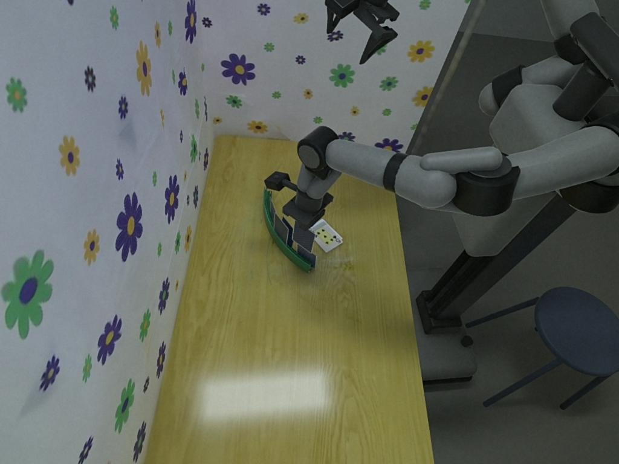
Is it the green curved card rack located at [289, 251] or pixel [586, 284] that's closer to the camera? Answer: The green curved card rack located at [289, 251].
Quick one: depth of pixel [564, 389]? Give it in m. Answer: 1.70 metres.
I want to know how far pixel [365, 9] is from the green curved card rack located at [289, 251]. Give it in m. Answer: 0.58 metres.
Looking at this photo, what's the depth of pixel [593, 8]? Give it in m. Answer: 0.74 metres.
I want to know how far pixel [561, 312] is from the camera. Give it in m. Answer: 1.38 metres.
am i right that pixel [479, 295] is further from camera than pixel [365, 9]
Return a boolean. Answer: True
